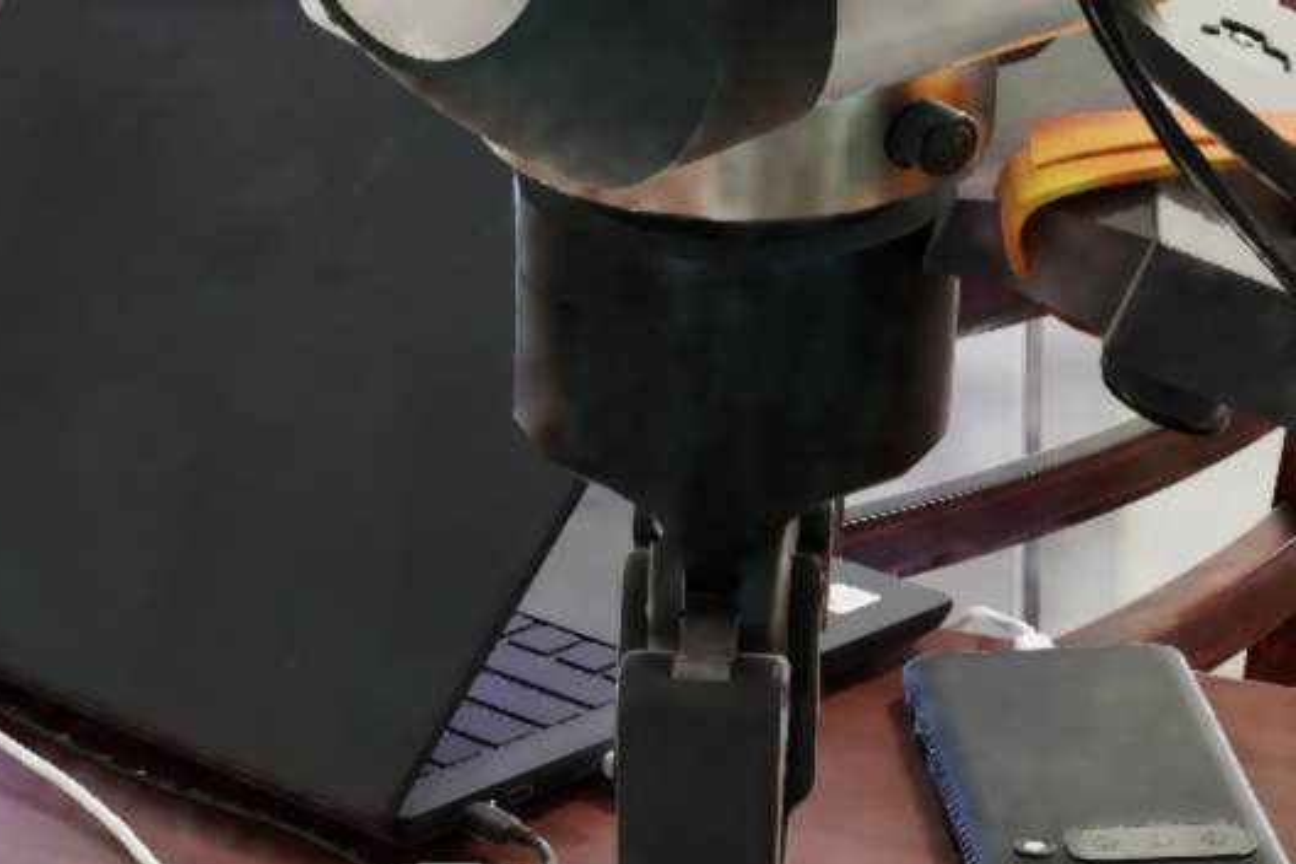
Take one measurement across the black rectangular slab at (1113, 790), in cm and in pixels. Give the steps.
Real size: about 8.2 cm
Opposite edges: (935, 798), (1249, 784)
Size in pixels = sqrt((1249 - 935)^2 + (798 - 784)^2) = 314 px
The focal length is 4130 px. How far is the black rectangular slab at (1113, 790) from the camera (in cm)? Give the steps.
Distance = focal length * real size / size in pixels = 4130 * 8.2 / 314 = 107.9 cm
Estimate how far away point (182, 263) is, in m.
1.204
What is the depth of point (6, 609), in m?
1.177
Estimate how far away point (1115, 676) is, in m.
1.152
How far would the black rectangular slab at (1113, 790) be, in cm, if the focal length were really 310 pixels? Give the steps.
Distance = focal length * real size / size in pixels = 310 * 8.2 / 314 = 8.1 cm
